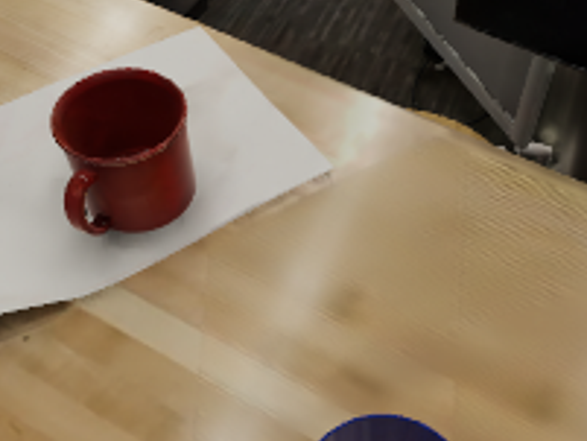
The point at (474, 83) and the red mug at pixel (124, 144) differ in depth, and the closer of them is the red mug at pixel (124, 144).
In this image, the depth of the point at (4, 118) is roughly 62.1 cm.
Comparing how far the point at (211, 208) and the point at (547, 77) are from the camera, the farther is the point at (547, 77).
